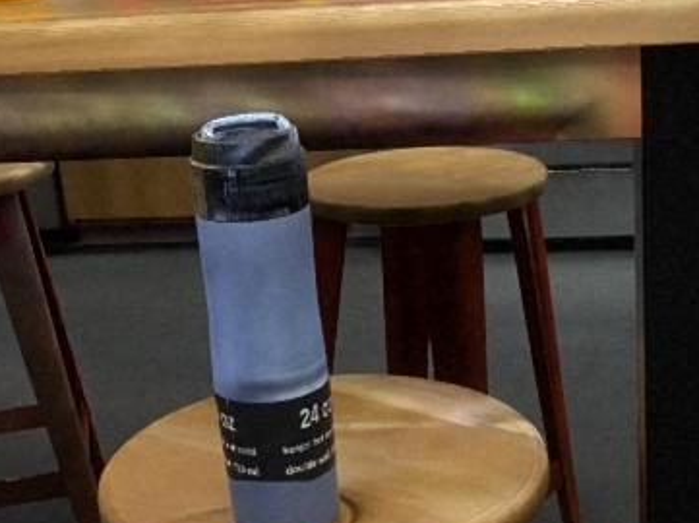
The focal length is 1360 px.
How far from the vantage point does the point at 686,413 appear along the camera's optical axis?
3.578 ft

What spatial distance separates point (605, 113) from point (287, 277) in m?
0.330

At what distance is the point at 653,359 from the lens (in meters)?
1.082

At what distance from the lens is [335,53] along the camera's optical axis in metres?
1.041

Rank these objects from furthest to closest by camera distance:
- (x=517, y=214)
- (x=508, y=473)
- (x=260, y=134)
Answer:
1. (x=517, y=214)
2. (x=508, y=473)
3. (x=260, y=134)

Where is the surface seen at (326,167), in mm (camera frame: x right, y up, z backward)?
(-31, 130, -1925)

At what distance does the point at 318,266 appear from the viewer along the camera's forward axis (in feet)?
6.054

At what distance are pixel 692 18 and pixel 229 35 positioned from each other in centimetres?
34.5

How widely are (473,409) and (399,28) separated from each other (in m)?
0.298

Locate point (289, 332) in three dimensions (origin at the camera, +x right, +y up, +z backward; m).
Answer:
(-0.037, -0.044, -0.843)

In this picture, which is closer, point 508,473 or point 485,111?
point 508,473

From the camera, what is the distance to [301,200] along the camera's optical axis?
831mm

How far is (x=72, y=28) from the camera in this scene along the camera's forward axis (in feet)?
3.520

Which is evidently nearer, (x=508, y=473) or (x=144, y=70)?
(x=508, y=473)

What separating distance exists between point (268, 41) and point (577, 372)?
1969 mm

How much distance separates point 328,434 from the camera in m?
0.882

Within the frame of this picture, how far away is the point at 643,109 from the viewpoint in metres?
1.024
